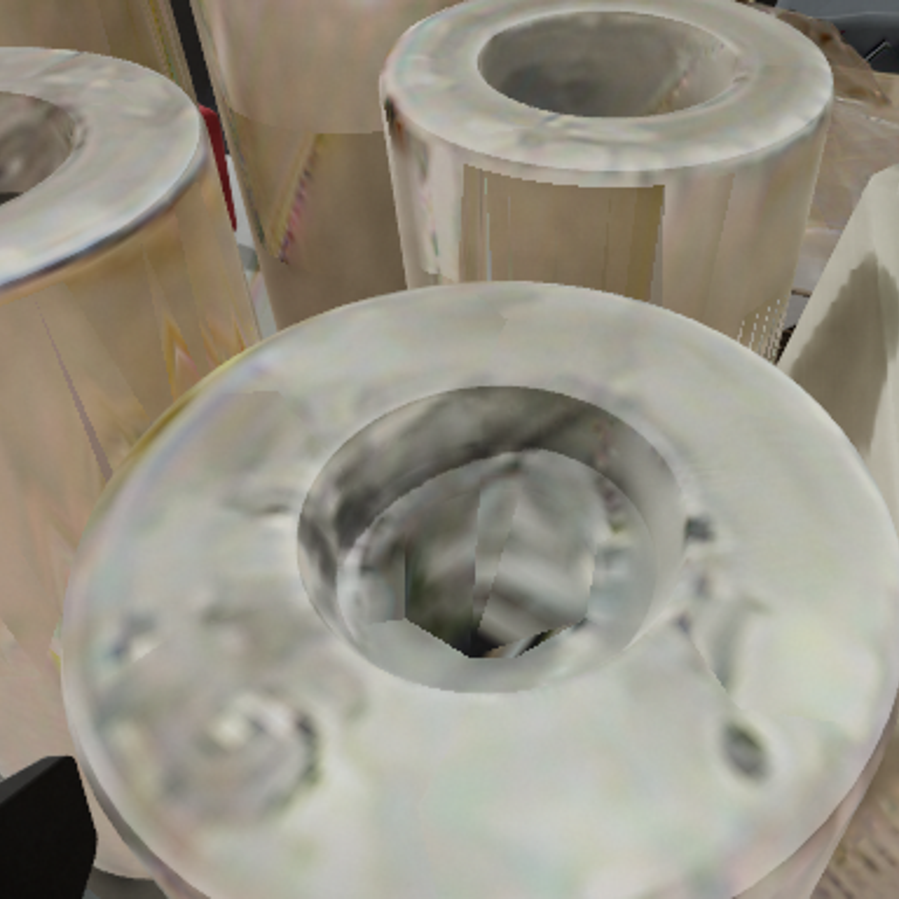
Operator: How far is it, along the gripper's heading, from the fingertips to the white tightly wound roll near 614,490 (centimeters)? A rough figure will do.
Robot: 2
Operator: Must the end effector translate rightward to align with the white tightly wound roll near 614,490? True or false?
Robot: True
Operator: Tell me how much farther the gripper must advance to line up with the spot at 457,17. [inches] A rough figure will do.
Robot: 6
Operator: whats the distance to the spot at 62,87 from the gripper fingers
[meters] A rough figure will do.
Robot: 0.16
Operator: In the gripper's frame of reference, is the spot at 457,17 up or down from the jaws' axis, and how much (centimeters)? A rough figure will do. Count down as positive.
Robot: -8
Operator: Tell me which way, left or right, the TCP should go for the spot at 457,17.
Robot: left
